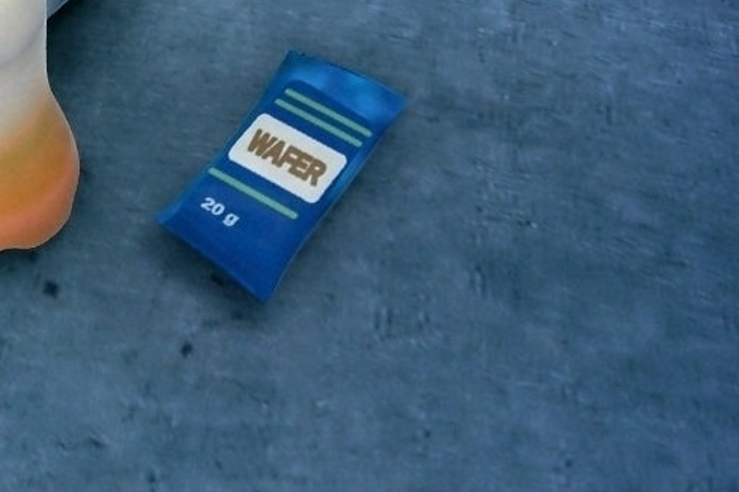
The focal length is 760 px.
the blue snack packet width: 55 mm.
